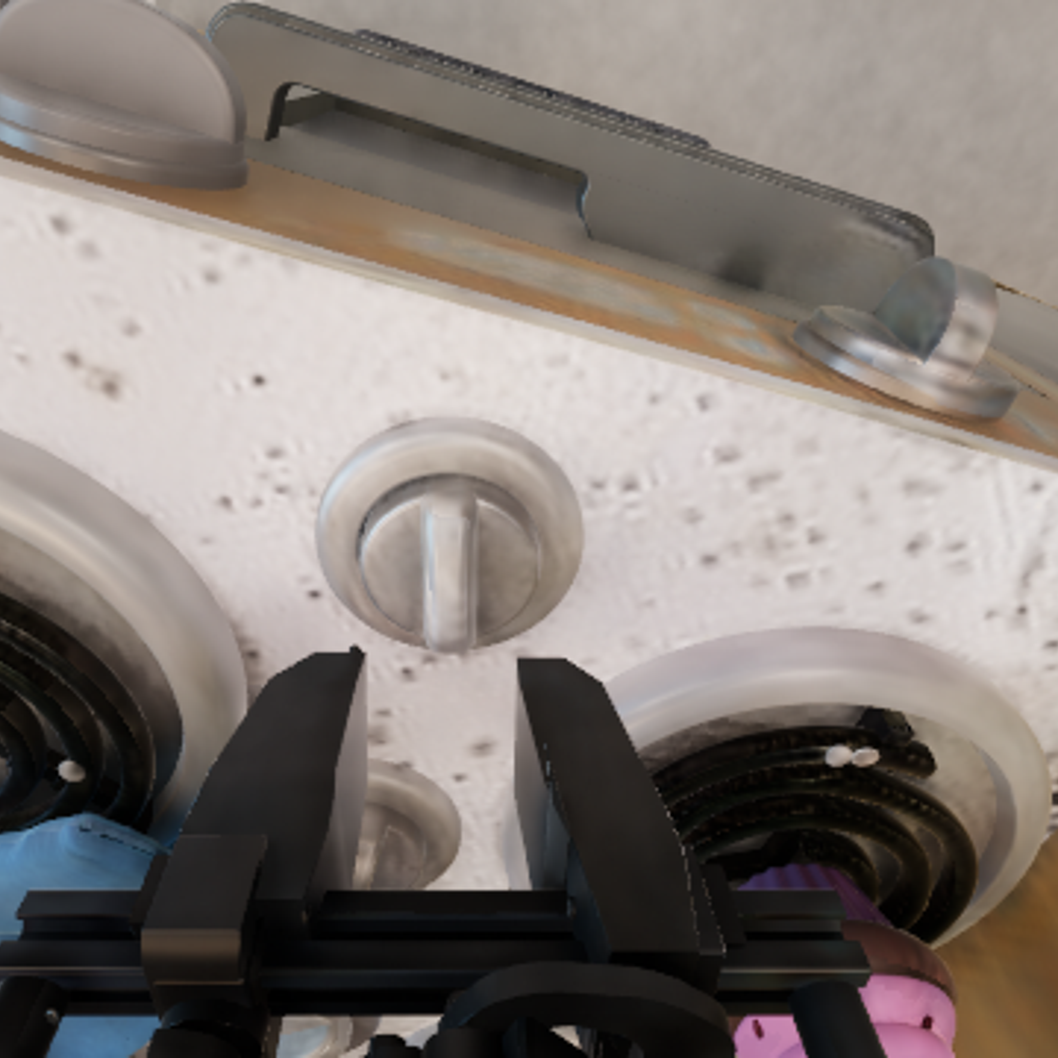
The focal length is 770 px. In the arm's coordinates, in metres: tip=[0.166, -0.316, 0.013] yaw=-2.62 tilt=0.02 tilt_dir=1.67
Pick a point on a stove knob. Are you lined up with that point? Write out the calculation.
Stove knob: at (462, 565)
Where the gripper would land: (445, 630)
Error right in the image ≈ 0.004 m
Error up in the image ≈ 0.014 m
Image right, in the arm's axes = (cos(yaw), sin(yaw)) = (cos(-2.62), sin(-2.62)) = (-0.867, -0.498)
Image up, in the arm's axes = (-sin(yaw), cos(yaw)) = (0.498, -0.867)
Move = error right * image right + error up * image up = 0.004 * (-0.867, -0.498) + 0.014 * (0.498, -0.867) = (0.004, -0.014) m
Target = tip + move = (0.166, -0.316) + (0.004, -0.014) = (0.170, -0.330) m
Distance to move = sqrt(0.004^2 + (-0.014)^2) = 0.015 m
Lined up (within 0.02 m)? 0.015 < 0.02, so yes
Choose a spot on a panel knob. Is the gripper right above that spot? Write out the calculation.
Panel knob: at (921, 321)
Where the gripper would land: (445, 630)
Error right in the image ≈ 0.113 m
Error up in the image ≈ 0.036 m
Image right, in the arm's axes = (cos(yaw), sin(yaw)) = (cos(-2.62), sin(-2.62)) = (-0.867, -0.498)
Image up, in the arm's axes = (-sin(yaw), cos(yaw)) = (0.498, -0.867)
Move = error right * image right + error up * image up = 0.113 * (-0.867, -0.498) + 0.036 * (0.498, -0.867) = (-0.080, -0.087) m
Target = tip + move = (0.166, -0.316) + (-0.080, -0.087) = (0.086, -0.403) m
Distance to move = sqrt((-0.080)^2 + (-0.087)^2) = 0.118 m
Lined up (within 0.02 m)? 0.118 >= 0.02, so no
